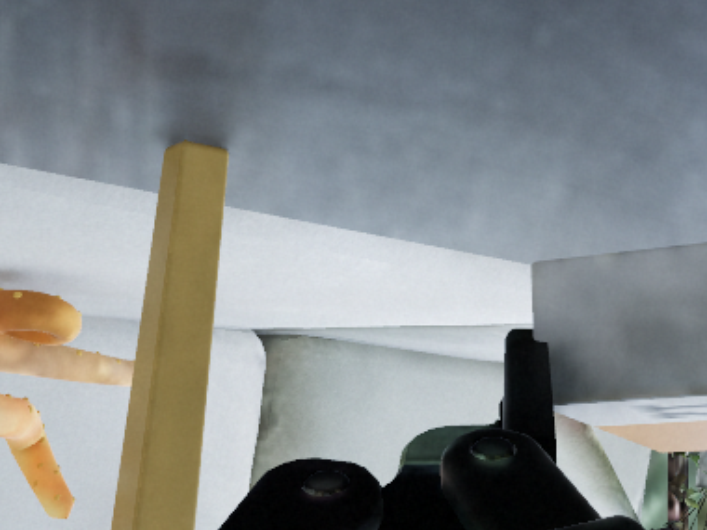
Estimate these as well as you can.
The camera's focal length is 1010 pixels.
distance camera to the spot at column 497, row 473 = 0.110 metres
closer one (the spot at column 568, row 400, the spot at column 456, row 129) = the spot at column 568, row 400
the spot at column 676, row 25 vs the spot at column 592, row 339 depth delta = 0.081 metres
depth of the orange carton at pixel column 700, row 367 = 0.138 metres
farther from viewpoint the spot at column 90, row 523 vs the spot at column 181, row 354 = the spot at column 90, row 523
